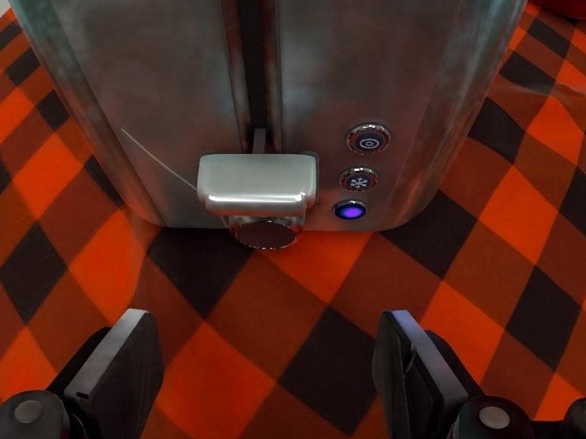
Depth to the point at (199, 157), please. around 4.0 inches
Any idea how far the point at (21, 180) is from the point at (410, 312)? around 9.0 inches
i need the depth for the point at (487, 335) around 5.8 inches
